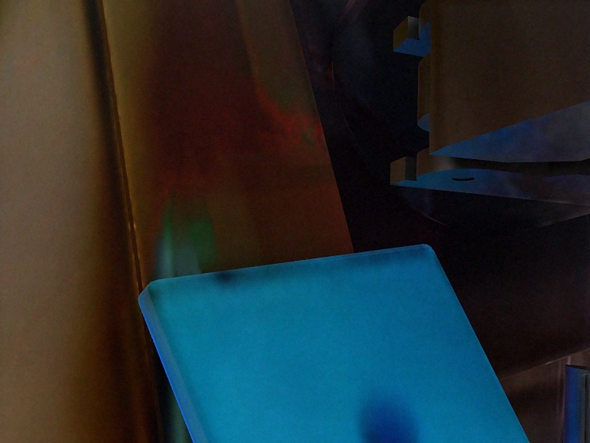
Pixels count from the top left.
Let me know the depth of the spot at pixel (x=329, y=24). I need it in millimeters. 234 millimeters or so.
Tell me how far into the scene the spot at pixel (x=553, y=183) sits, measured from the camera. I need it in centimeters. I'd estimate 6.5 centimeters.
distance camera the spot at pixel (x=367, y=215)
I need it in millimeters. That's 209 millimeters.
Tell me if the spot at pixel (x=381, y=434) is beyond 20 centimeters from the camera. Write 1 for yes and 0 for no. 0
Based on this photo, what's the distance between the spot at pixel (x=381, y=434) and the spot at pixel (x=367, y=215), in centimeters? Straight line: 10.6 centimeters.
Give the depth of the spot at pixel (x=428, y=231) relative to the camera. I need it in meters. Its depth is about 0.222 meters.
